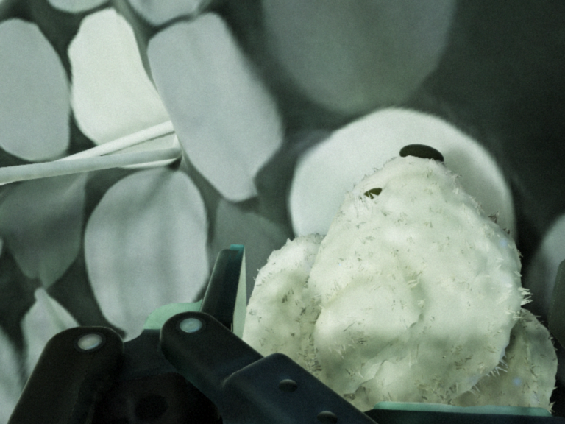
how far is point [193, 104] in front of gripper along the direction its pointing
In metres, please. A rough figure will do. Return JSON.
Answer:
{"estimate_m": 0.09}
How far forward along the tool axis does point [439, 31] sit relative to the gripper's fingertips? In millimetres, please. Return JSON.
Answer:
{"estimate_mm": 47}
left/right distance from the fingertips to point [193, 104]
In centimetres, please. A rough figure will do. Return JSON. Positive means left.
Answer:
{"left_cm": 7}
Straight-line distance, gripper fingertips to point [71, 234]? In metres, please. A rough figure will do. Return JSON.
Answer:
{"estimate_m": 0.23}
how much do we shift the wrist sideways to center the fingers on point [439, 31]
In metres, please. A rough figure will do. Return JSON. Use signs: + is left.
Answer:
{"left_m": -0.02}
